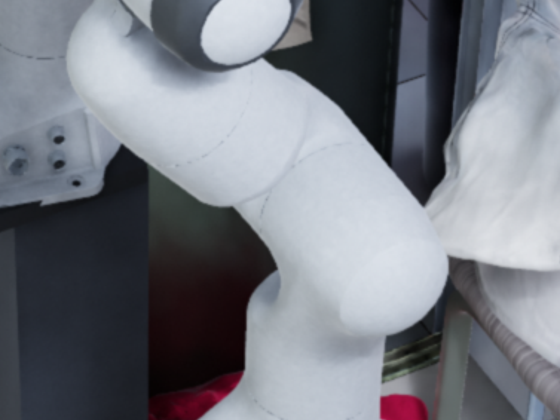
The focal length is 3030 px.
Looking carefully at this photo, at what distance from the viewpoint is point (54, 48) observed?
270.8 cm

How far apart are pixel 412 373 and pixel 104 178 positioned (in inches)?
36.06

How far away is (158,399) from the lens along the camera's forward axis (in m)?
3.457

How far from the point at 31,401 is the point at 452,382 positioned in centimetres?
60.4

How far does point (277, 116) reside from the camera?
2157mm

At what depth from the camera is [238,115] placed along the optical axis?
6.963 feet

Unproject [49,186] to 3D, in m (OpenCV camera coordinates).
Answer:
(-0.212, -0.022, 2.785)

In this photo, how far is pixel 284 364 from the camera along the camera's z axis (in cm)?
236.0

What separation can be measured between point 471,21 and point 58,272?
2.223ft

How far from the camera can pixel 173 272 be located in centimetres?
334.9

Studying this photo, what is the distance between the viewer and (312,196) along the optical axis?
2245mm

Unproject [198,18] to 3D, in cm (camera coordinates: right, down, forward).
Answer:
(-5.3, -12.5, 197.0)

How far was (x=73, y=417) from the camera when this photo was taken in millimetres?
3021

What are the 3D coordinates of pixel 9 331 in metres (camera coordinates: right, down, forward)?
(-0.261, 0.118, 2.924)

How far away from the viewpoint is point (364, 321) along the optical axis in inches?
87.69
